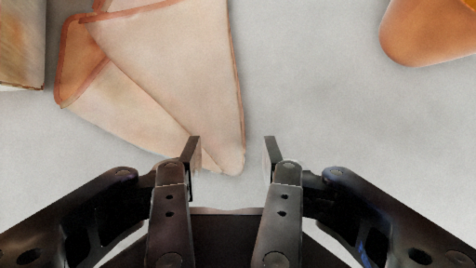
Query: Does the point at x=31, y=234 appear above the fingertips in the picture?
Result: no
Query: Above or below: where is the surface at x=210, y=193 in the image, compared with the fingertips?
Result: below
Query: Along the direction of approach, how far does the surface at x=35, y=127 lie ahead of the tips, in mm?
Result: 43 mm
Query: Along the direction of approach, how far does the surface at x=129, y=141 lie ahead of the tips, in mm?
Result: 32 mm
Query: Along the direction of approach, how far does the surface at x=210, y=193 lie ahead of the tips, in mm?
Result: 16 mm
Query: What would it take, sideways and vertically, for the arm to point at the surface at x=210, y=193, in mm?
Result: 17 mm to the left; 42 mm down
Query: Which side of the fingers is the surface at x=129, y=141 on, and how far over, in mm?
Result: 77 mm to the left
